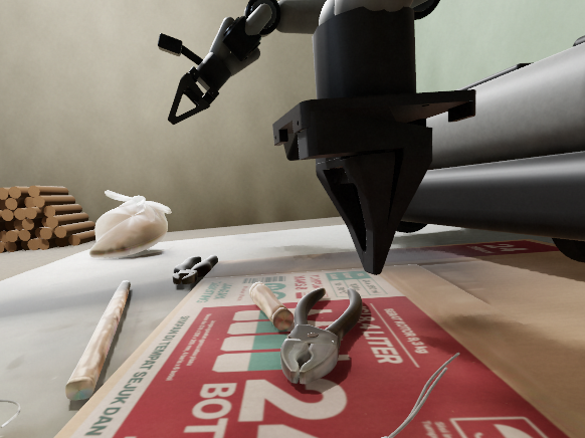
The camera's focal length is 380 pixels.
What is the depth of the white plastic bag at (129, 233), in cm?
79.7
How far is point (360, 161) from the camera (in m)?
0.20
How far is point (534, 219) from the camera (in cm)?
31.7
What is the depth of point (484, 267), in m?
0.39
